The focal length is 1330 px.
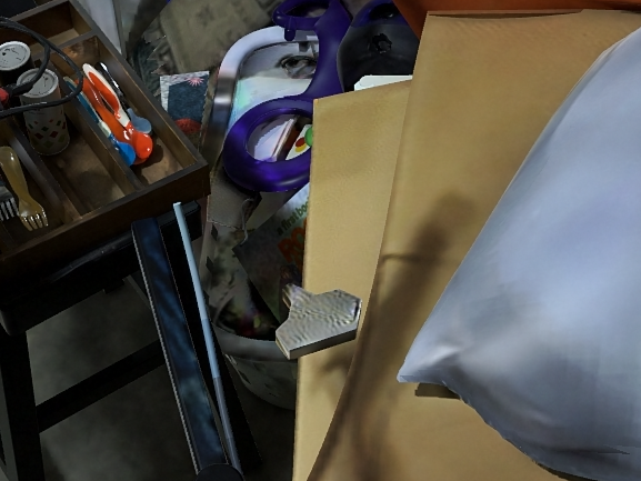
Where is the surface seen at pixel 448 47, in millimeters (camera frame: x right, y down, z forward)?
(114, -172, 1191)

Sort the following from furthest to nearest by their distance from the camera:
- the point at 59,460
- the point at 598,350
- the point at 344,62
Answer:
the point at 59,460
the point at 344,62
the point at 598,350

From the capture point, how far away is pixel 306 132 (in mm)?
1879

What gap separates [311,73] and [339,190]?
846 millimetres

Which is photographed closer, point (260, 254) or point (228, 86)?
point (260, 254)

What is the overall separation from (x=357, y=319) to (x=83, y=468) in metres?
1.092

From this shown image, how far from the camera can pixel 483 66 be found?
1184 mm

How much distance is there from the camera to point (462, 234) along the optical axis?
108.6 centimetres

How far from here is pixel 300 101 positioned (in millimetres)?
1920

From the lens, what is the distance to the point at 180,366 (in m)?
0.807

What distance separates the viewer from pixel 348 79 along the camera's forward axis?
72.07 inches

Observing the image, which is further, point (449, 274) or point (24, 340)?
point (24, 340)

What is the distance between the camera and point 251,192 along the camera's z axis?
73.97 inches

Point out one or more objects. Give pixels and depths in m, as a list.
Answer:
- purple plastic ring [248,174]: 1.850 m

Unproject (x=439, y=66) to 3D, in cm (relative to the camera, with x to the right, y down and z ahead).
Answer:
(10.5, -15.4, 118.1)

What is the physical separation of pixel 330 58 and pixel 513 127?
2.836 feet

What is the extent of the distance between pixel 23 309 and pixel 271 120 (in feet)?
2.447

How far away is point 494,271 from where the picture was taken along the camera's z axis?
97.6 cm
